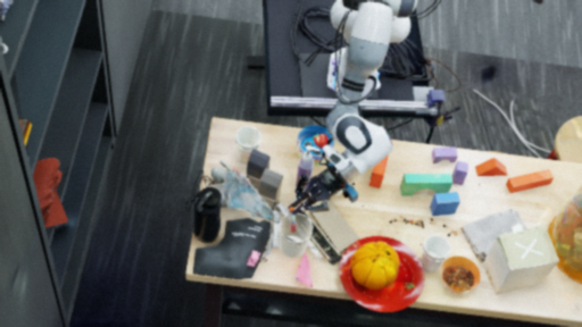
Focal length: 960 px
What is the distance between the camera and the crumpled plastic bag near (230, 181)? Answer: Approximately 2.8 metres
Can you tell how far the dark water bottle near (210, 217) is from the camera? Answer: Approximately 2.8 metres
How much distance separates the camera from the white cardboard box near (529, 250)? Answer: Approximately 2.8 metres
